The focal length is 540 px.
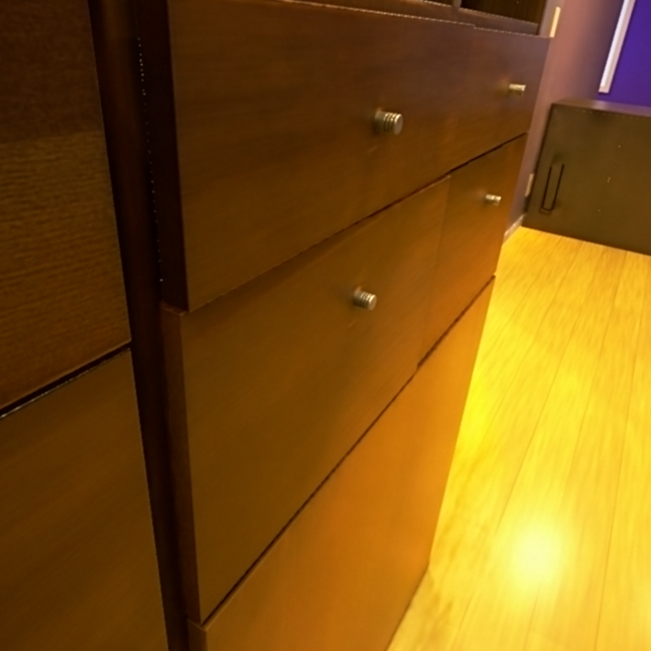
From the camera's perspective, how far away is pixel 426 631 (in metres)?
1.104

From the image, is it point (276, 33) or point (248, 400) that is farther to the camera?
point (248, 400)

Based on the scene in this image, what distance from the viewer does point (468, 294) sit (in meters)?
0.751

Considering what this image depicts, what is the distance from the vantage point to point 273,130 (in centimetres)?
24.7

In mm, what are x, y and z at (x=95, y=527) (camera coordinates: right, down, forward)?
(-96, 85, 232)

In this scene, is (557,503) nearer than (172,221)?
No

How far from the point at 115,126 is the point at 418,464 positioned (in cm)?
67.9

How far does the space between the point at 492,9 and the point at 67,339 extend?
76.1cm

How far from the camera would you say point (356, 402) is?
468mm

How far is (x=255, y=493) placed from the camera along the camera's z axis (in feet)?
1.162

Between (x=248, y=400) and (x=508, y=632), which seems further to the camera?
(x=508, y=632)

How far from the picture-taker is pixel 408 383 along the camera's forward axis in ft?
1.962

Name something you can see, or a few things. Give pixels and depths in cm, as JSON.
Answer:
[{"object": "drawer", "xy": [251, 170], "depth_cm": 24.2}]

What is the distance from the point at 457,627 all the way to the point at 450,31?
1119mm

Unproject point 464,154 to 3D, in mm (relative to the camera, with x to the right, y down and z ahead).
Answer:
(138, -169, 530)

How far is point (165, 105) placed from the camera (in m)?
0.196

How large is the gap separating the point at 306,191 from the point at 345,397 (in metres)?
0.203

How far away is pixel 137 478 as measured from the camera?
246 millimetres
